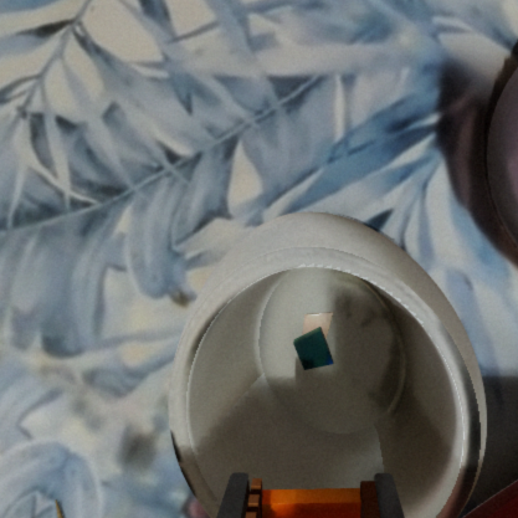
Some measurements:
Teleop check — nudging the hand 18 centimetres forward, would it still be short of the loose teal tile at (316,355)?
no

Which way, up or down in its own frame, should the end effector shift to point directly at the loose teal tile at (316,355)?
down

